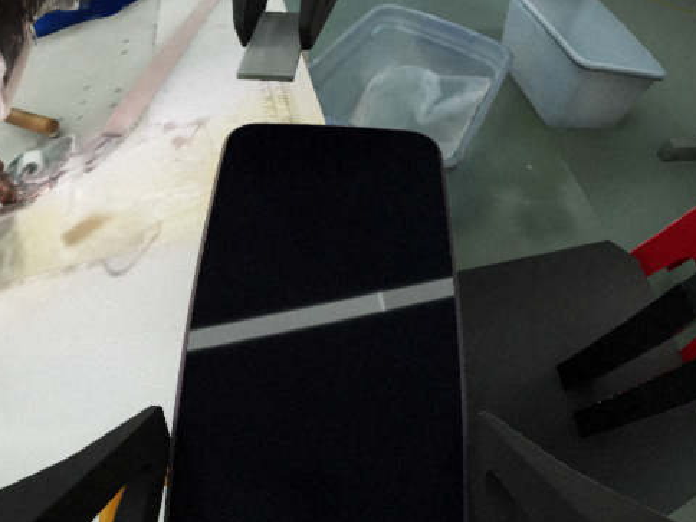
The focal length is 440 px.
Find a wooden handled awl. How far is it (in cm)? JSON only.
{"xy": [43, 127], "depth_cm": 25.5}
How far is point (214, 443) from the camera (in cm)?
10.5
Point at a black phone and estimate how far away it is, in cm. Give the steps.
Location: (357, 289)
Edge pixels: (178, 376), (464, 376)
Size in pixels = 464 - 178 = 286 px
True size: about 7.7 cm
Depth = focal length * true size / size in pixels = 440 * 7.7 / 286 = 11.8 cm
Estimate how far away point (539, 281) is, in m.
0.83
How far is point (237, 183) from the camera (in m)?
0.14
